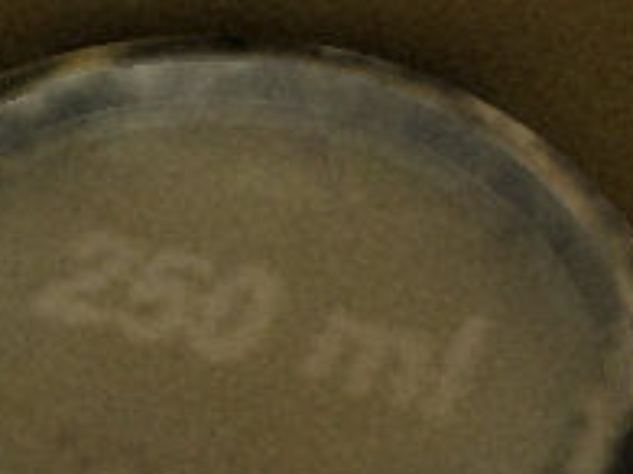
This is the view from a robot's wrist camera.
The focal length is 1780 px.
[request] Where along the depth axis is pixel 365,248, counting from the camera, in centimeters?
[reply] It's roughly 9.4 cm from the lens.
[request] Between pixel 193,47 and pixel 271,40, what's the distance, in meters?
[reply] Close to 0.004 m.
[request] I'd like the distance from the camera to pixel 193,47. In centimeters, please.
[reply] Depth: 10.1 cm.
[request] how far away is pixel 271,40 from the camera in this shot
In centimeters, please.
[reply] Close to 10.2 cm.
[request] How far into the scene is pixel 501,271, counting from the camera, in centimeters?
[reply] It's roughly 9.3 cm from the lens.
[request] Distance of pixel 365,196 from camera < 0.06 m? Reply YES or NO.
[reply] NO
